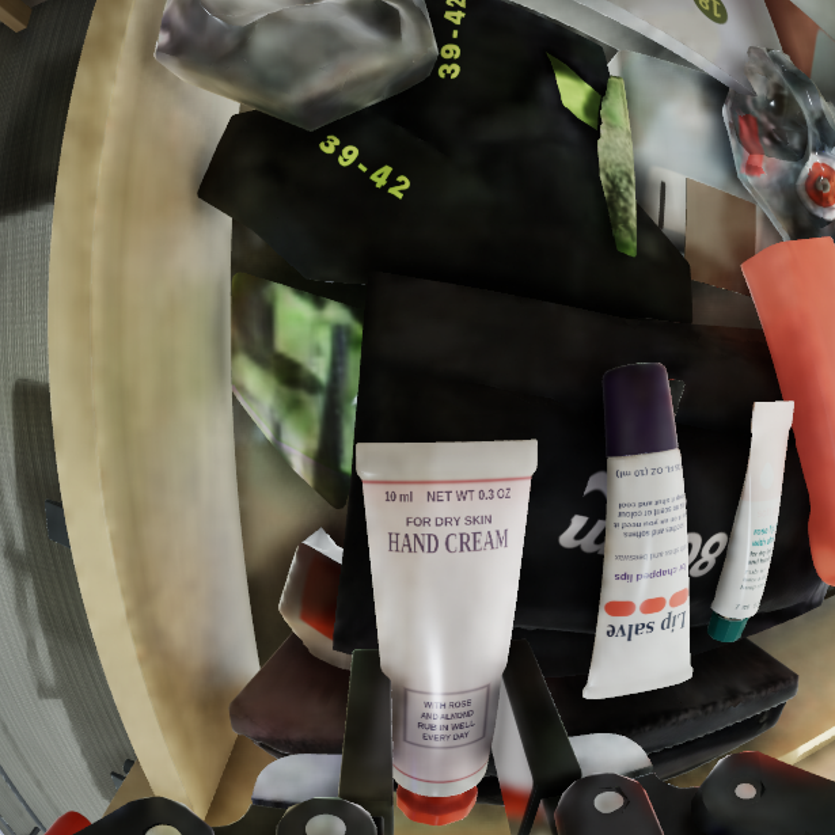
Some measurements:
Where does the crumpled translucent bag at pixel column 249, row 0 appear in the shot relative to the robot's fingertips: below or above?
Above.
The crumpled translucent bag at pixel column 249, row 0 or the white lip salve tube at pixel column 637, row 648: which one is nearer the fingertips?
The white lip salve tube.
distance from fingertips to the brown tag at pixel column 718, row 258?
About 15.3 centimeters.
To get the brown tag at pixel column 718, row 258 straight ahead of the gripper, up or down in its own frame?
Up.
